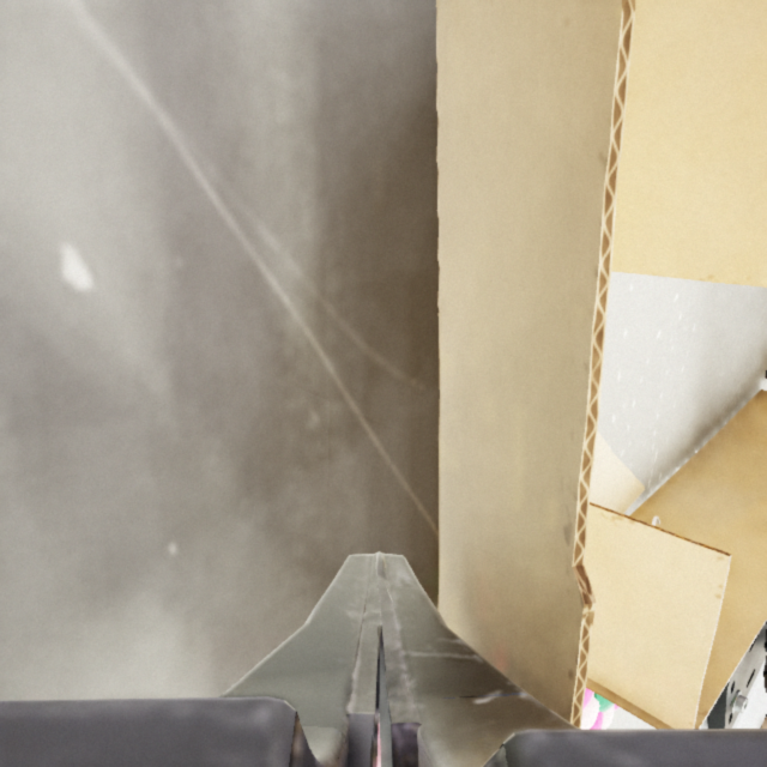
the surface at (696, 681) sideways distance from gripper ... right by 0.082 m
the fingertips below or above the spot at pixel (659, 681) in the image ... above
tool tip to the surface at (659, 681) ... 0.118 m
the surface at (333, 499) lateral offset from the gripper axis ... left by 0.008 m
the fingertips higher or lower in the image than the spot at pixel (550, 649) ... higher
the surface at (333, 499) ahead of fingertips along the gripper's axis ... 0.026 m
